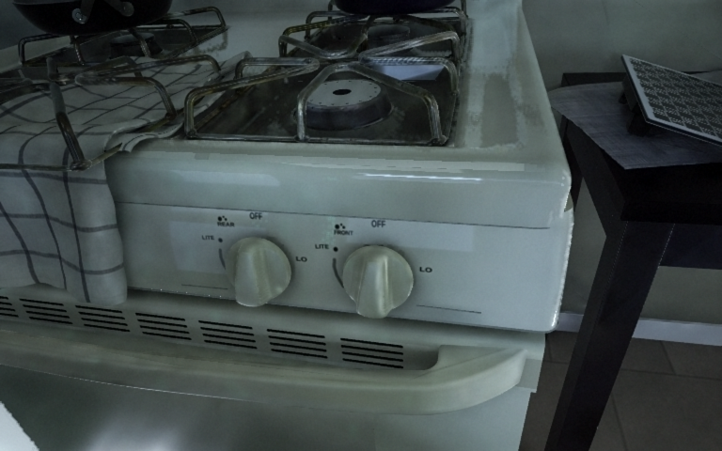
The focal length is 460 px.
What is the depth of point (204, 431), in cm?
51.0
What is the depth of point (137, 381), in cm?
36.7
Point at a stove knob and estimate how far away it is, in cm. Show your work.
Position in the image: (378, 274)
Endpoints: (361, 248), (393, 308)
Size in pixels = √((393 − 361)² + (308 − 248)²) = 68 px
Actual size ≈ 4.7 cm
Depth = focal length × actual size ÷ size in pixels = 460 × 4.7 ÷ 68 = 31.8 cm
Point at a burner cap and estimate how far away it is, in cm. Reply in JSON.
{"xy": [378, 33], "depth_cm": 59.8}
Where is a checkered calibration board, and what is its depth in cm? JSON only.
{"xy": [699, 103], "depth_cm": 67.8}
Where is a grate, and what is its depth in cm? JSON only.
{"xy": [80, 77], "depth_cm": 38.8}
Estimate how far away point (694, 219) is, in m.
0.55
